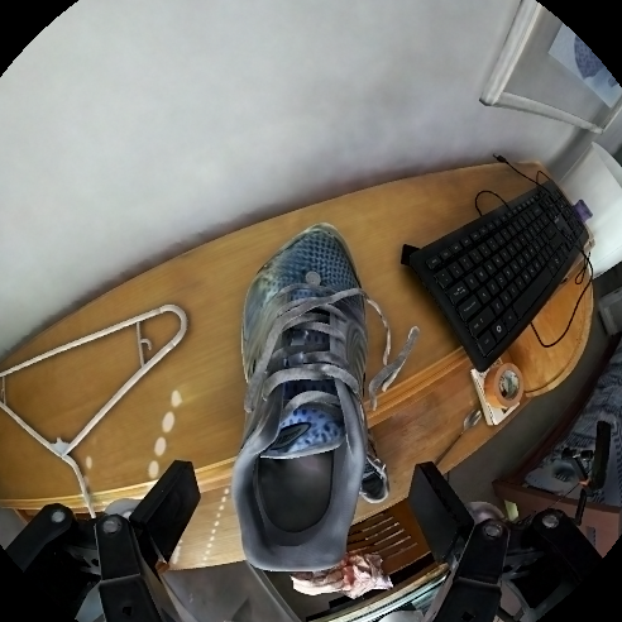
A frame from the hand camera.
Of the two, the orange tape roll at (496, 395) and the white clothes hanger at (63, 450), the farther is the orange tape roll.
The distance between the lens and the black keyboard at (492, 286) is 236 mm.
As the crow flies, the black keyboard at (492, 286) to the white clothes hanger at (63, 450) is 509 mm.
Between the spot at pixel (298, 272) and the spot at pixel (339, 320), the one more in the foreground is the spot at pixel (339, 320).
From where the picture was taken, the spot at pixel (262, 526) is about 117 mm away.
The camera is separated from the spot at pixel (293, 470) by 179 mm.
